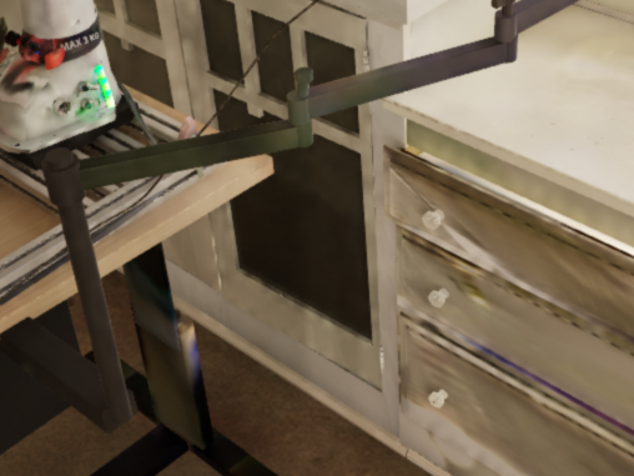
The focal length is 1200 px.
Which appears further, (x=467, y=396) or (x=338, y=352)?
(x=338, y=352)

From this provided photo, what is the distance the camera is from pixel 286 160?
2.280 metres

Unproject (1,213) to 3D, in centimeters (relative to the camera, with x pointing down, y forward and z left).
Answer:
(-3.7, 176.7, 46.5)

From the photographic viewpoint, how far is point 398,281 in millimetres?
2195

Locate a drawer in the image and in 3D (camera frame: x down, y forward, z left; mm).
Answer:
(508,410), at (307, 2148, -342)

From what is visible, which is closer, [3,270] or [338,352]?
[3,270]

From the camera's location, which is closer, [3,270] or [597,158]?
[3,270]

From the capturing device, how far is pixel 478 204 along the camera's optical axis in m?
1.892

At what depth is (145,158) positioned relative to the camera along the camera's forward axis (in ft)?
4.148

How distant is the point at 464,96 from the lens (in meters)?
1.927

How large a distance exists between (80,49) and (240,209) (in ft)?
2.465

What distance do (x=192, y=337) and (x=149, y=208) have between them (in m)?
0.518

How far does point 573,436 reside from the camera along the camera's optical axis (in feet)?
6.742

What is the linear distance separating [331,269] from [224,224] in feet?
0.962

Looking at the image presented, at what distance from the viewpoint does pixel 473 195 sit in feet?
6.221

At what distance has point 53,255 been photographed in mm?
1640

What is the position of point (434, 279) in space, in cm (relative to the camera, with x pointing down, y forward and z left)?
(7.2, 210.9, -20.6)

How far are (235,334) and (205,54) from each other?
75.5 centimetres
